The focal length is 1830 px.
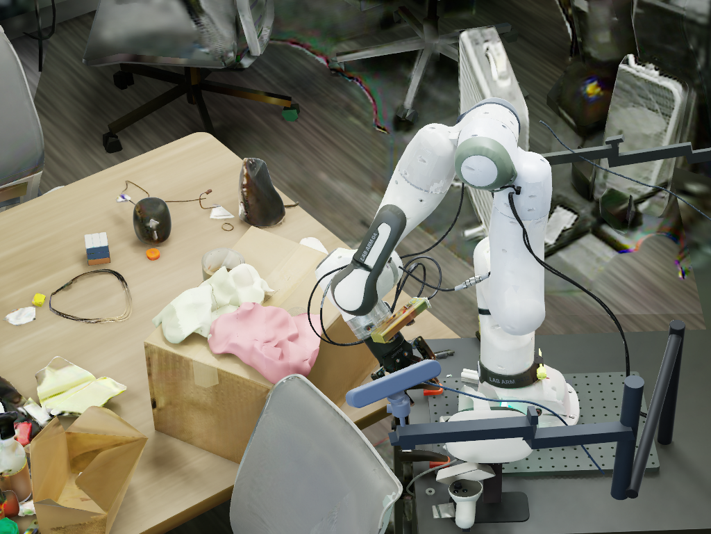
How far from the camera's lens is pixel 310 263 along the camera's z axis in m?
4.162

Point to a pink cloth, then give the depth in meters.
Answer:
(240, 332), 3.918 meters

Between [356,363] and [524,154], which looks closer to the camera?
[524,154]

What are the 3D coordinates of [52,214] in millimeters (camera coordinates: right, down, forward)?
(-790, -137, 4769)

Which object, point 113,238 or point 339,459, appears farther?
point 113,238

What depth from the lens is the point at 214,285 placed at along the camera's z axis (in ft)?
13.093

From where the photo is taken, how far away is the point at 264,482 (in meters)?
3.765

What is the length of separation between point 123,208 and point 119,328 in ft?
1.590

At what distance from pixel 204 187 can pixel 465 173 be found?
1569 mm

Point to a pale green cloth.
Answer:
(250, 284)

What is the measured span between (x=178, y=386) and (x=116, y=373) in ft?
1.107

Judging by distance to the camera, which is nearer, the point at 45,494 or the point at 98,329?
the point at 45,494

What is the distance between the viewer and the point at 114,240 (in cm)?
467.7

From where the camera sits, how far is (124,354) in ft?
14.201

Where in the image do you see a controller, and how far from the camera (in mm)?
[467, 484], 3637 mm

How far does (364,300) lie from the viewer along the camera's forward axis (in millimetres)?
3599

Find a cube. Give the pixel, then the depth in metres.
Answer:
(98, 251), 4.573 metres

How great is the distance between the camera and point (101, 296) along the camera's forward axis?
4.500m

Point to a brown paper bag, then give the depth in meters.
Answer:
[59,488], 3.954 meters

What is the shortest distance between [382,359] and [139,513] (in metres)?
0.642

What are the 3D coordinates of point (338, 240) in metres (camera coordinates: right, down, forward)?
(-0.043, -0.068, 4.658)

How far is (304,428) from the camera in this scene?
3684 mm
